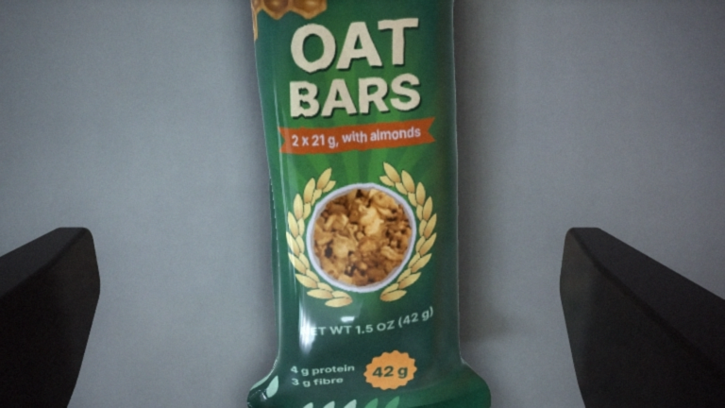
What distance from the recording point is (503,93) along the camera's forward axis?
0.193 meters

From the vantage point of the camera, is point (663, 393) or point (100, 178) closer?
point (663, 393)

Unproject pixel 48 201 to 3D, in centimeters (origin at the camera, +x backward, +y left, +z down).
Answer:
(-19.0, 7.1, -0.1)

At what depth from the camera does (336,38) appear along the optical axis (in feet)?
0.535

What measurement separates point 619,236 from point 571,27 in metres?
0.052

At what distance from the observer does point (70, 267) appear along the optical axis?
105mm

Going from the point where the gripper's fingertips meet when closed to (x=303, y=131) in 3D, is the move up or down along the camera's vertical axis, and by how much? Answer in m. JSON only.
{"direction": "up", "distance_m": 0.022}

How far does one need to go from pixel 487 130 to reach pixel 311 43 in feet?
0.171

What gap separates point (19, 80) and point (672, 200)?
153mm

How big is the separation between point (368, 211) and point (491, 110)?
0.140ft

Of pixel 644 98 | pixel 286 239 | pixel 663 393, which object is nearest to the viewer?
pixel 663 393

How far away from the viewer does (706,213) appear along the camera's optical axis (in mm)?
206

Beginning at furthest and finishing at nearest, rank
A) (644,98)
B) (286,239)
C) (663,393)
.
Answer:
(644,98) → (286,239) → (663,393)

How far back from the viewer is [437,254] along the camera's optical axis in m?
0.177

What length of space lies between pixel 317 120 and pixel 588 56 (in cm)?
6.8

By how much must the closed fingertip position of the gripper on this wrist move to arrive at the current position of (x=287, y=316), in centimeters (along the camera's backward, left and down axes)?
(-6.4, 1.2, 1.6)

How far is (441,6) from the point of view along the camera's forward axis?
0.538ft

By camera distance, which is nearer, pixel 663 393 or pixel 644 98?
pixel 663 393

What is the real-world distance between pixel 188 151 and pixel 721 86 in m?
0.125

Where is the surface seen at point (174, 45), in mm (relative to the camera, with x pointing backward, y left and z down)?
(-184, 41, -34)

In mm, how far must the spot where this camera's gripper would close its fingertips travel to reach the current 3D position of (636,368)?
44

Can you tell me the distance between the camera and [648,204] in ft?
0.668

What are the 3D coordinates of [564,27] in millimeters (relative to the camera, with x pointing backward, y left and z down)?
(-190, -46, -40)

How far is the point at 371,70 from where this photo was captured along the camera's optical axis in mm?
165

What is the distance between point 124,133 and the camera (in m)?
0.188

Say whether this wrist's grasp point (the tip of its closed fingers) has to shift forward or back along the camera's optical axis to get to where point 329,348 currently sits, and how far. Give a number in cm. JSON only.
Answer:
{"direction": "forward", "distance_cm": 6.4}
